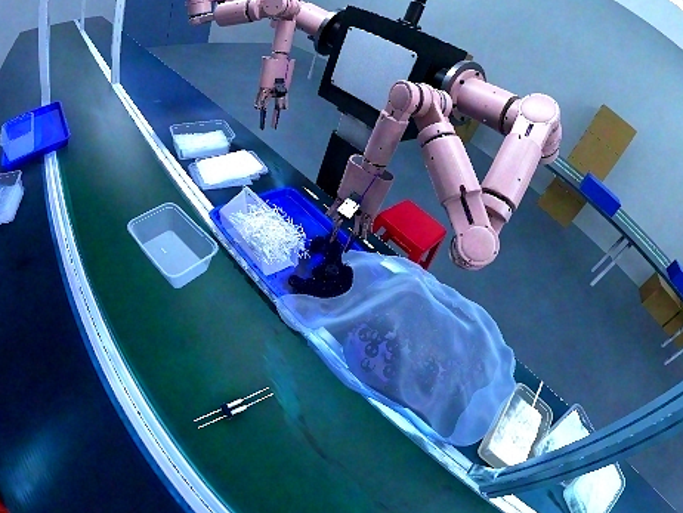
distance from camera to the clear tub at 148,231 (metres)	0.606
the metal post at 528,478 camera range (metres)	0.352
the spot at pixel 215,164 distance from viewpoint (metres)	0.819
